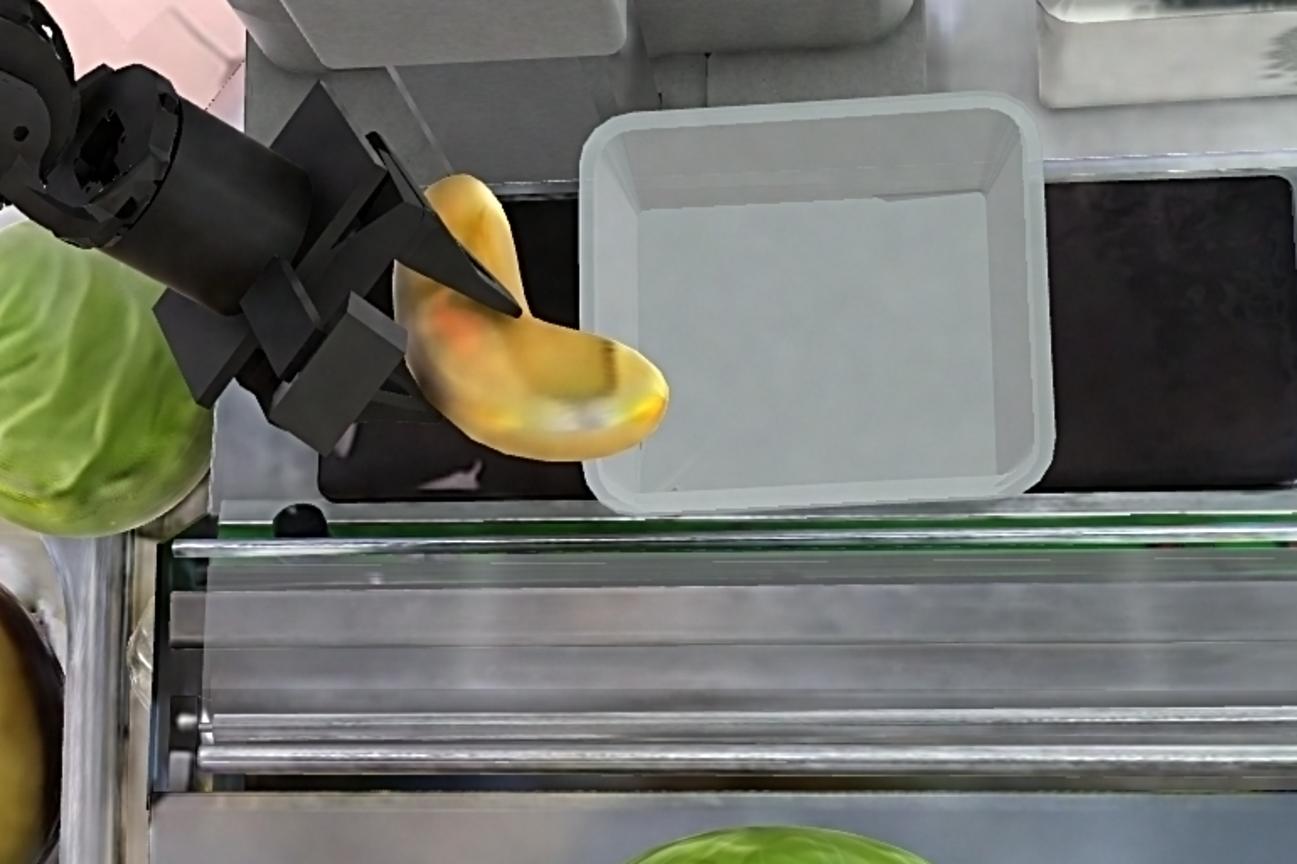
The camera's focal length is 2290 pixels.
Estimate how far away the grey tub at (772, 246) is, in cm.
85.4
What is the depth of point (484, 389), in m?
0.816
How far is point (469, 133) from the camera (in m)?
1.379
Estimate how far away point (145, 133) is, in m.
0.718
